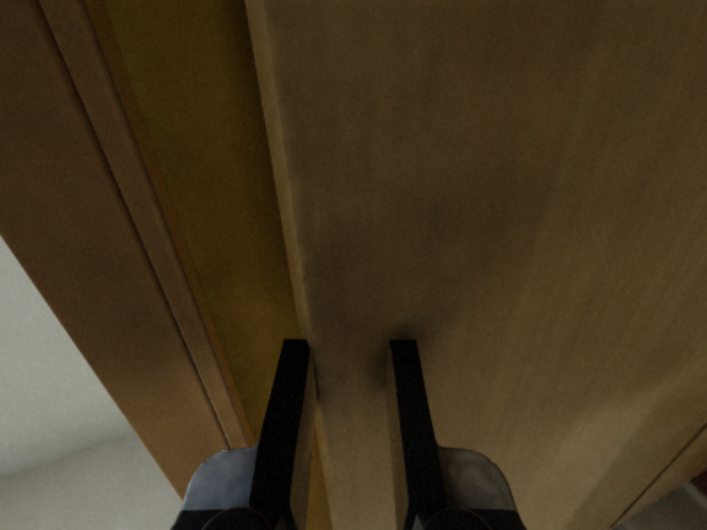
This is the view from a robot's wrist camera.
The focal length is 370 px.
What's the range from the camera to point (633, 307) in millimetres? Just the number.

136

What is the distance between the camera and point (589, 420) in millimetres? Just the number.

189

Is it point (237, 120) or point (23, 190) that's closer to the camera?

point (23, 190)

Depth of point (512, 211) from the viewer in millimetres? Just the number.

84

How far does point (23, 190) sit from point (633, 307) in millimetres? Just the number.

177

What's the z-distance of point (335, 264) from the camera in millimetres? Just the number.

73

